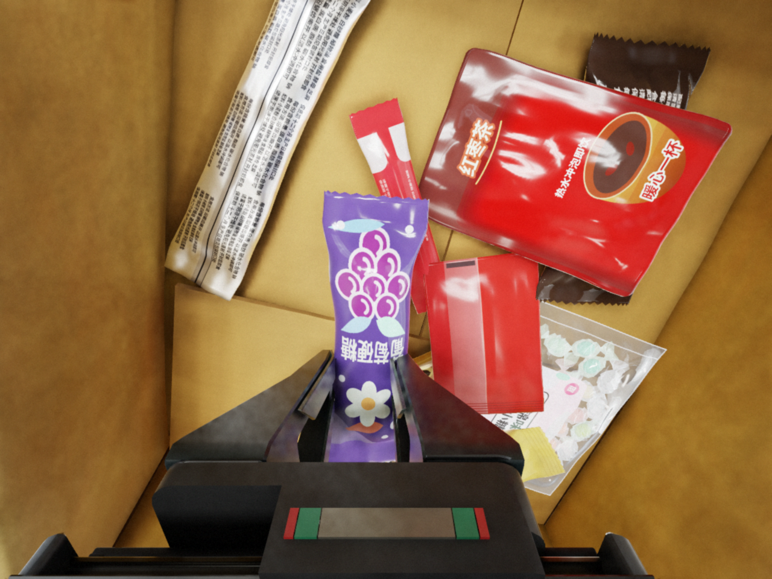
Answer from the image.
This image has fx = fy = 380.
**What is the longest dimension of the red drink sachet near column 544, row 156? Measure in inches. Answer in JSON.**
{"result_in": 4.1}

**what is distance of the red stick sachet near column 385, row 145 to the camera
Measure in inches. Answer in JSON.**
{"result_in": 6.3}

